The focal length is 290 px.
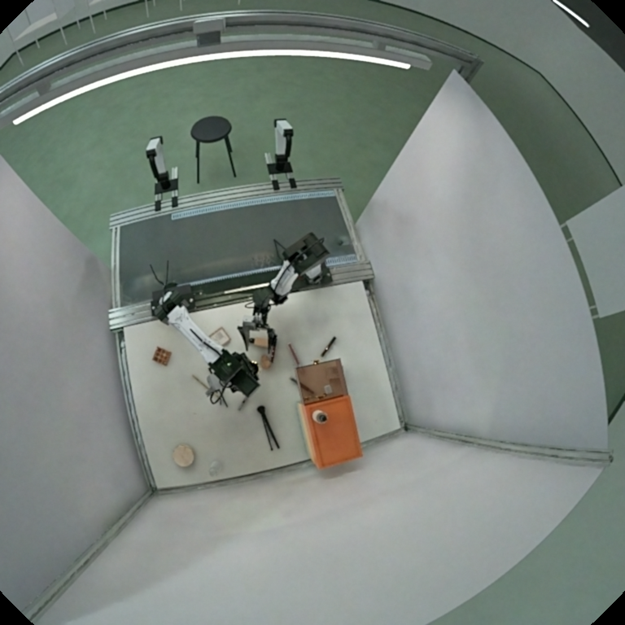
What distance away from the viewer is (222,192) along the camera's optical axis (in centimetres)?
130.6

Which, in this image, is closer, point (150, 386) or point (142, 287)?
point (150, 386)

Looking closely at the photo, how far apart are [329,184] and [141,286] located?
3.517 ft

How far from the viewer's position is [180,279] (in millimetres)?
1164

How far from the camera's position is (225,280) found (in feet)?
3.951

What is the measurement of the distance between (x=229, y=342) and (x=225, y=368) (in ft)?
1.417

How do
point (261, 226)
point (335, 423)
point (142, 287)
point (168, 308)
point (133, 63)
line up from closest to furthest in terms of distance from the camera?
point (133, 63), point (168, 308), point (335, 423), point (142, 287), point (261, 226)

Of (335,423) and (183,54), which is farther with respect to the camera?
(335,423)

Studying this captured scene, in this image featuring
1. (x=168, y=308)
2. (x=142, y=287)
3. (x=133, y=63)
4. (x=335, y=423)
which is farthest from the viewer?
(x=142, y=287)

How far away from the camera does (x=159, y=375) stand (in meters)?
1.056

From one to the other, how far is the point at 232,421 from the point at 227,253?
2.374 feet

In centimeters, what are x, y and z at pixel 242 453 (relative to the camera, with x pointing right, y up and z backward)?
(-28.1, -57.1, -104.8)

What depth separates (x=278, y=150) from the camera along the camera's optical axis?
1278 mm

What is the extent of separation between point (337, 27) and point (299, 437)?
4.341 feet

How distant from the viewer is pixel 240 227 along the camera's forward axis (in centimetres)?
127.5

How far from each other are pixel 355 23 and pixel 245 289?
104.3cm

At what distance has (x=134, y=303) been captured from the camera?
43.27 inches

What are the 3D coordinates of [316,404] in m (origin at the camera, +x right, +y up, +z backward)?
(0.012, -0.311, -0.938)

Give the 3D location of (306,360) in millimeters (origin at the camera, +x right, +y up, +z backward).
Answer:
(-25, -202, -1191)

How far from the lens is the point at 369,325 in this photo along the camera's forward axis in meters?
1.283

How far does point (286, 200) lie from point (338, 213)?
0.883 feet

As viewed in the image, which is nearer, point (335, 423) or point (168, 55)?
point (168, 55)

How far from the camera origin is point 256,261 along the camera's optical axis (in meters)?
1.249
